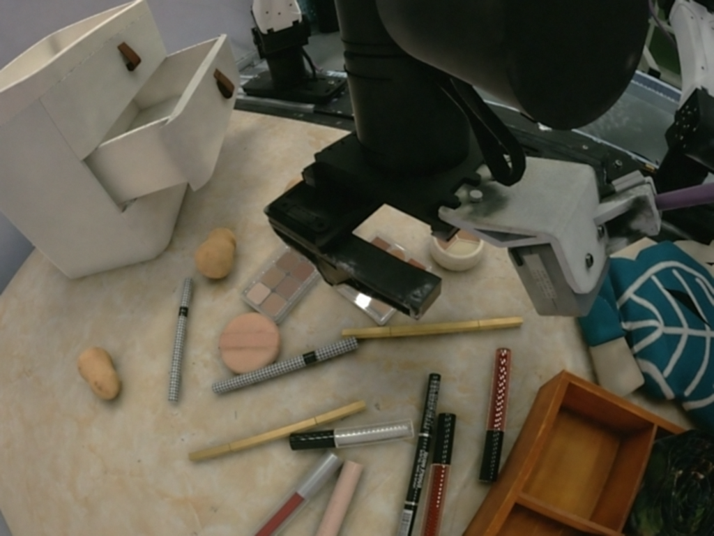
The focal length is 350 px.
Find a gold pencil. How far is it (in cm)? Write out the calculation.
Pixel: (442, 327)
Edge pixels: (390, 331), (478, 325)
Apparent size = sqrt((478 - 390)^2 + (331 - 325)^2) = 88 px
Actual size: about 7.4 cm
Depth = focal length * actual size / apparent size = 350 * 7.4 / 88 = 29.4 cm
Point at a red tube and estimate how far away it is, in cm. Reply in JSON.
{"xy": [434, 526], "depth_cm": 18.4}
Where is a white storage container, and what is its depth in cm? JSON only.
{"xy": [125, 149], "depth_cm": 26.1}
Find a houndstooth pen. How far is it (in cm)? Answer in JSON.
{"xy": [264, 373], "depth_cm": 26.7}
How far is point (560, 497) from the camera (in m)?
0.185
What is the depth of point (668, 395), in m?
0.196
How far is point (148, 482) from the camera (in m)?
0.224
